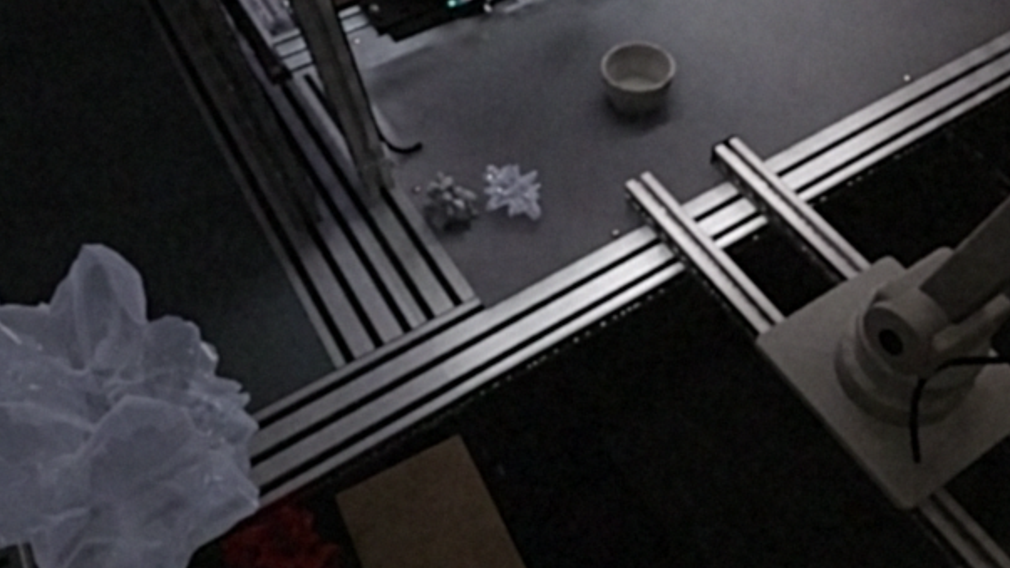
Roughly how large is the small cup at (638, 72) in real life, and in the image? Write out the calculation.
True size ≈ 8.9 cm
Opposite edges: (638, 42), (638, 115)
Size in the image = 115 − 42 = 73 px
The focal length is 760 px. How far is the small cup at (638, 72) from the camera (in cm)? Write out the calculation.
Distance = focal length × true size / size in the image = 760 × 8.9 / 73 = 92.7 cm
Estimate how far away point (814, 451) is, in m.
1.472
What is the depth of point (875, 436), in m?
0.632
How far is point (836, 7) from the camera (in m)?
1.002
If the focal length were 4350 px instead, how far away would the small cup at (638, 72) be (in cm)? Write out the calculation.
Distance = focal length × true size / size in the image = 4350 × 8.9 / 73 = 530.3 cm
